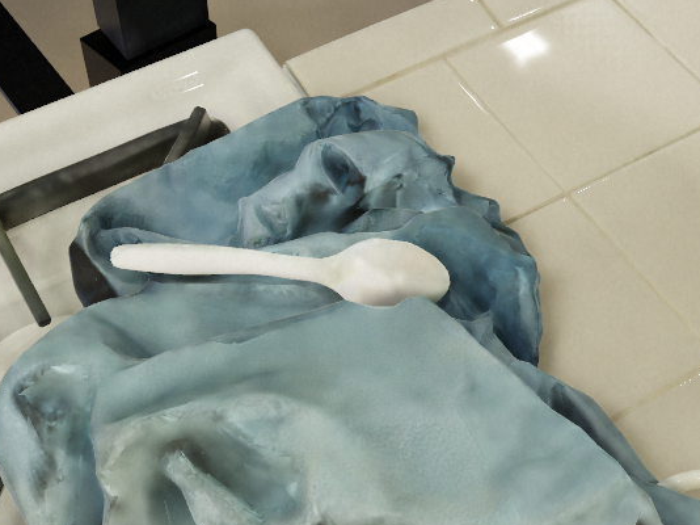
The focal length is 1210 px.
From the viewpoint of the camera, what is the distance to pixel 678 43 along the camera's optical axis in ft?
2.211

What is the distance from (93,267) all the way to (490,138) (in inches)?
8.95

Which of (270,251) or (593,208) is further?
(593,208)

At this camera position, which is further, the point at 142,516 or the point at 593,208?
the point at 593,208

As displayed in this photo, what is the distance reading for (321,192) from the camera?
0.537m

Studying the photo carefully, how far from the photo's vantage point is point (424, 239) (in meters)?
0.513

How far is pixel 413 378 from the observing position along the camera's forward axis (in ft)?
1.464

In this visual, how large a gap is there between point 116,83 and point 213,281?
0.614 feet

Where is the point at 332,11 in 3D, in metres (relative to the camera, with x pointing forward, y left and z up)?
(1.991, 0.029, 0.417)

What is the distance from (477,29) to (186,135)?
188 mm

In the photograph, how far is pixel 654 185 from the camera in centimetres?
61.4

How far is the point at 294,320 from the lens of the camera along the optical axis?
46.3cm

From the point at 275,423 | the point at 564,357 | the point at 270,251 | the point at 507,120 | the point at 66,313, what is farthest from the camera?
the point at 507,120

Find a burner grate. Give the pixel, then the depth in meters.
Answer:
(34,202), 0.596 meters

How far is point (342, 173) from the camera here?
55.0 cm

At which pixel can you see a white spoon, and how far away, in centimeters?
(374, 271), 49.5 centimeters

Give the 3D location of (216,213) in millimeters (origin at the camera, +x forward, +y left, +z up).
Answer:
(585, 65, 24)

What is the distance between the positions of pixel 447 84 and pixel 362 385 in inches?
10.31

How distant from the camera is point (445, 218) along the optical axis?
518 mm
